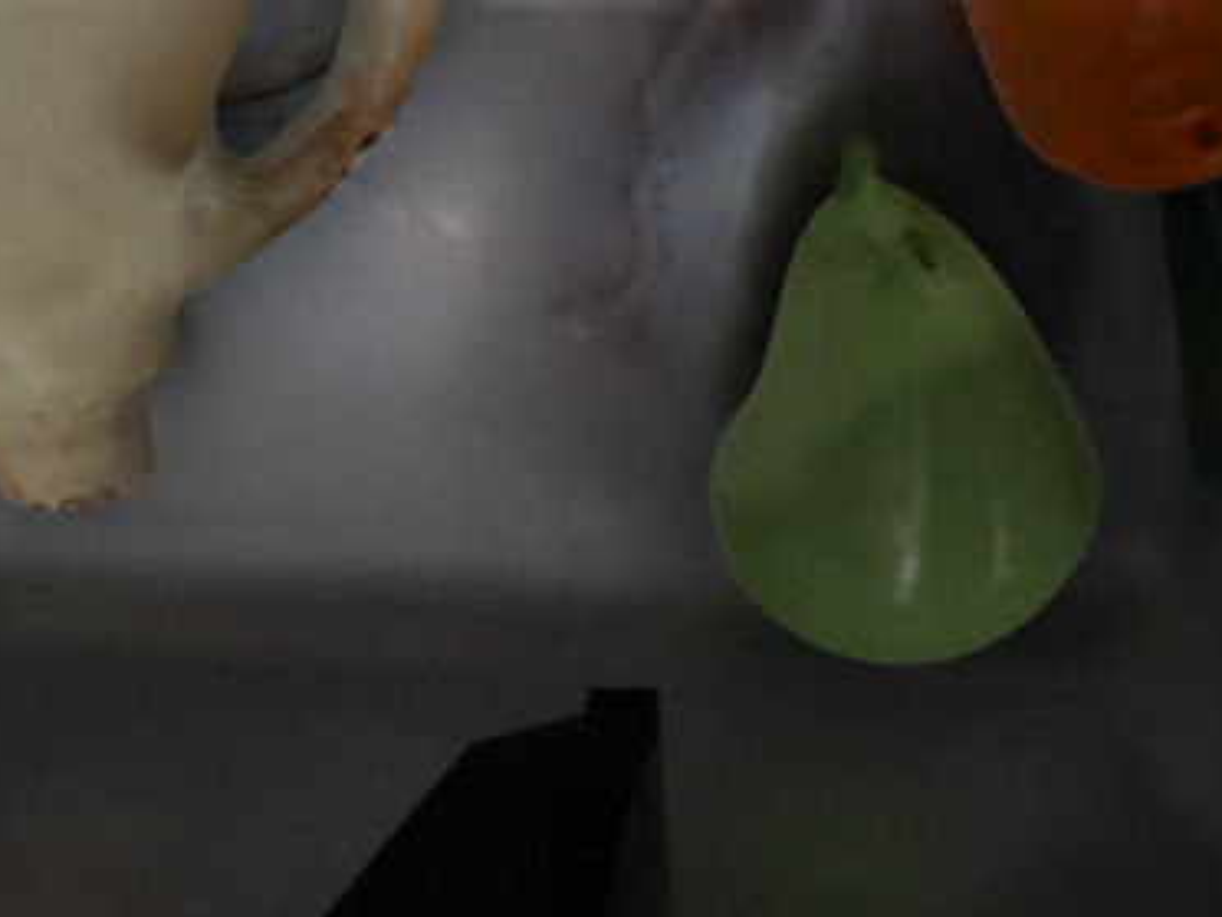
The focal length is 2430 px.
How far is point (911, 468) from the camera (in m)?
0.201
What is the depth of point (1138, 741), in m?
0.240
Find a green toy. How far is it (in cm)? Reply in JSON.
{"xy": [839, 465], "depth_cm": 20.2}
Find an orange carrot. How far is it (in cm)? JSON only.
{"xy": [1059, 67], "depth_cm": 19.2}
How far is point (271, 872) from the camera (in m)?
0.202
